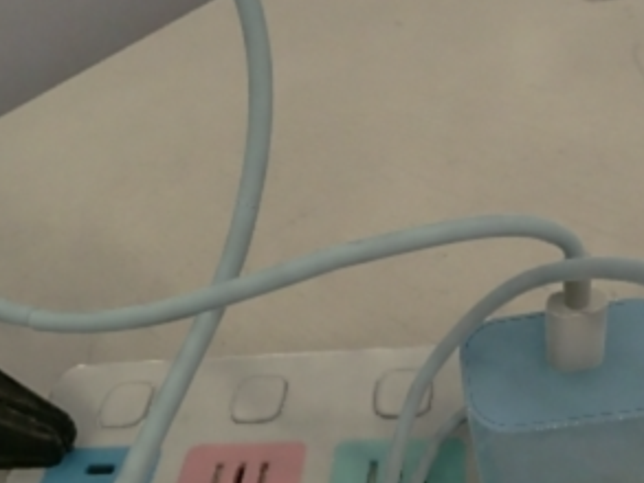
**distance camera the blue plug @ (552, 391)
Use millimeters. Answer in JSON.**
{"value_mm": 108}

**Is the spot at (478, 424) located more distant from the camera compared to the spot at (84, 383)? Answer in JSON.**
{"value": false}

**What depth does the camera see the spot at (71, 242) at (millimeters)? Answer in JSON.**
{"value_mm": 325}

